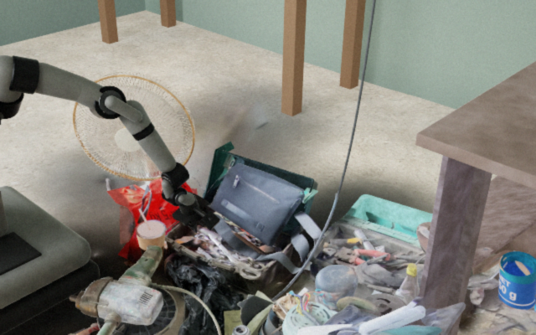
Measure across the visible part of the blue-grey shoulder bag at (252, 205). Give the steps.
Physical size ≈ 19.0 cm
Edge pixels: (240, 226), (271, 174)
Size in the image = √((271 - 240)² + (226 - 174)²) = 61 px
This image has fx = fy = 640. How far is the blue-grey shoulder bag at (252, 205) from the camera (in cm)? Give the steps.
Depth = focal length · physical size / size in the image = 640 · 19.0 / 61 = 199.3 cm
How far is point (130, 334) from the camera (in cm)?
144.1
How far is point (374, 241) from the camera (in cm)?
197.0
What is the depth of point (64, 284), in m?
1.760
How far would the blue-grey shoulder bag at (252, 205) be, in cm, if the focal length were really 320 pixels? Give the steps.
Depth = focal length · physical size / size in the image = 320 · 19.0 / 61 = 99.7 cm
